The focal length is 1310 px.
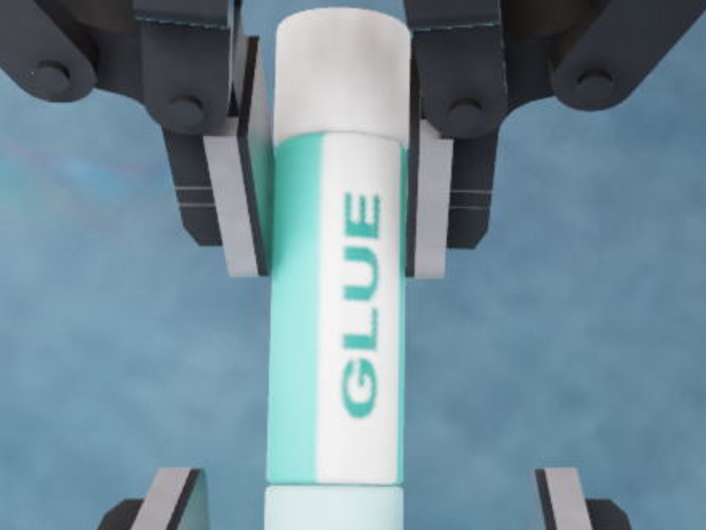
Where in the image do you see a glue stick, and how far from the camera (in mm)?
[346, 394], 215 mm

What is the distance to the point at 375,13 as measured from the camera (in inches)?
8.94

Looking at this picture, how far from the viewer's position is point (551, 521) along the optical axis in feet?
0.62

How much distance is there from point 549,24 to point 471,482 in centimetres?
21.6

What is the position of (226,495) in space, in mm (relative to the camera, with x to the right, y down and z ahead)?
(-36, 66, 380)

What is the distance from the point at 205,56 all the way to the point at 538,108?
227 mm

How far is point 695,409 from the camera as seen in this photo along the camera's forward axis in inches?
14.87

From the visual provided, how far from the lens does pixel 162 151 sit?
0.40 metres

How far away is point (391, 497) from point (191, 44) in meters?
0.08

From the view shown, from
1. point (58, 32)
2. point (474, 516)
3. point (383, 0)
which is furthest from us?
point (383, 0)

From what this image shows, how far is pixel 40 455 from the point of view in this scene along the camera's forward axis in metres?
0.39

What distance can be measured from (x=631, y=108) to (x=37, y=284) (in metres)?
0.18

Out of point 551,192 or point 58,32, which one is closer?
point 58,32

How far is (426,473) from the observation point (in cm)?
37.9

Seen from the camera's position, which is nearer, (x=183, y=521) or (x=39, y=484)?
(x=183, y=521)

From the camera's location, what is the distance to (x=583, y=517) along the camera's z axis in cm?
18.8

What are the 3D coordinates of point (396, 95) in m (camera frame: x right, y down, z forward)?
(0.008, -0.029, 0.228)

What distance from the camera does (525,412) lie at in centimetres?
38.0
